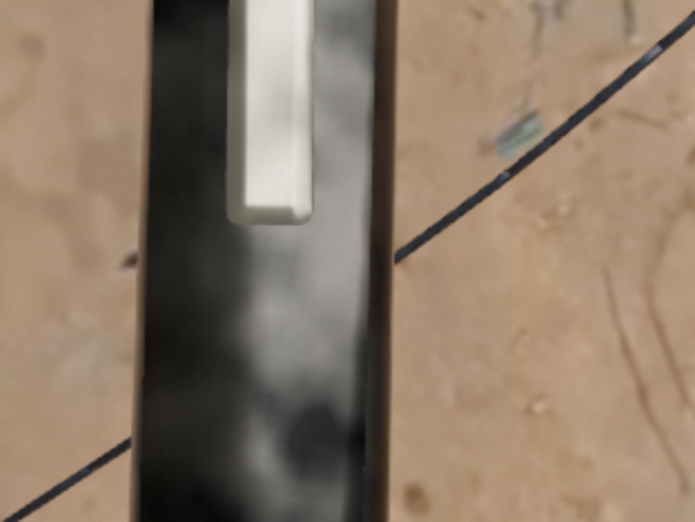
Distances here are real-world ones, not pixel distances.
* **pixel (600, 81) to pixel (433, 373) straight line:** 10.1cm
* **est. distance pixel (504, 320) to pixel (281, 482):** 49.1cm
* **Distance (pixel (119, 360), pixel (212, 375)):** 46.7cm
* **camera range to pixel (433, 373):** 56.4cm
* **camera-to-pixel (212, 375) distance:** 8.1cm
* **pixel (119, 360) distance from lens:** 54.4cm
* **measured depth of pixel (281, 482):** 8.0cm
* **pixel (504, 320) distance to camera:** 57.0cm
